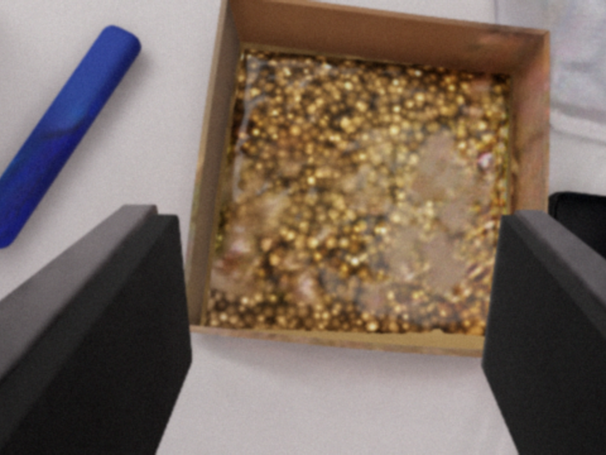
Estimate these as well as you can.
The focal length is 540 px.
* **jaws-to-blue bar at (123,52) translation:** left: 9.8 centimetres; up: 1.8 centimetres; forward: 20.9 centimetres
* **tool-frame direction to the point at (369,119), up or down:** down
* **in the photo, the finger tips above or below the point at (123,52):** below
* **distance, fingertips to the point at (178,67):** 23.3 centimetres
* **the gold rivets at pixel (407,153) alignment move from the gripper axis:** right: 3.5 centimetres; down: 2.8 centimetres
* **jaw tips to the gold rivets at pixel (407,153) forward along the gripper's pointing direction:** 18.9 centimetres
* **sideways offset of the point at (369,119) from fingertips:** right: 1.7 centimetres
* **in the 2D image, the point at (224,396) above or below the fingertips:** below
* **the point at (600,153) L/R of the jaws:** right
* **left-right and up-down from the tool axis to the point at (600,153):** right: 13.7 centimetres; down: 3.2 centimetres
